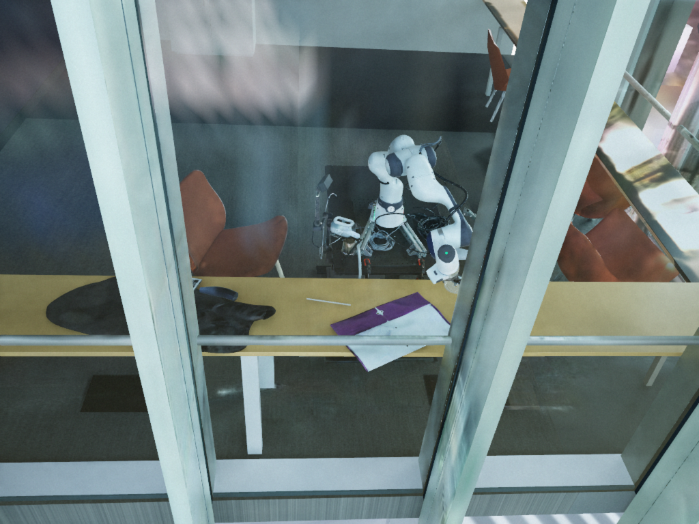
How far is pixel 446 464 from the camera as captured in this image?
2.36 metres

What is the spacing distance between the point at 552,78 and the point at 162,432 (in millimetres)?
1473

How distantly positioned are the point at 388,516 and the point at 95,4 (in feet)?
8.37

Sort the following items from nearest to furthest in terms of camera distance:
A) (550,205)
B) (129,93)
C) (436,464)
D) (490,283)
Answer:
(129,93) → (550,205) → (490,283) → (436,464)

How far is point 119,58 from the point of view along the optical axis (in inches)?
48.35

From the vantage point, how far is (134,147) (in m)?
1.35

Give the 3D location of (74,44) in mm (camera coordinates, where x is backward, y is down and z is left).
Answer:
(-1095, -394, 498)

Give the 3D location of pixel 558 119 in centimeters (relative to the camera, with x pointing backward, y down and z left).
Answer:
(-137.6, -32.4, -47.7)

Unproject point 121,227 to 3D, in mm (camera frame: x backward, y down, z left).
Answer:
(-1353, -77, 510)

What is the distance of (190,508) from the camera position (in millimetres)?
2119

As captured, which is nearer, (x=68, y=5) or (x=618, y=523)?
(x=68, y=5)

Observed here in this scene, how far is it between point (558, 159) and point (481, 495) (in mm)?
1964

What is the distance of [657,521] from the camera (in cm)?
268.8

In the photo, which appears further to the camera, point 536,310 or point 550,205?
point 536,310

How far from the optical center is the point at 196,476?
225.8cm

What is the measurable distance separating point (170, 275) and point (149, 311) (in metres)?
0.25

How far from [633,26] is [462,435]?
145.2cm

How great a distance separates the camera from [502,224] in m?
1.75

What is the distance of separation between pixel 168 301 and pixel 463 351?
3.382 feet

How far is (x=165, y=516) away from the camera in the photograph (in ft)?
9.07

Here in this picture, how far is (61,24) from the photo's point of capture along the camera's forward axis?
3.516 feet

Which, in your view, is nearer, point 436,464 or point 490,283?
point 490,283

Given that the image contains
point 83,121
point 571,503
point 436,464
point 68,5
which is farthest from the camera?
point 571,503
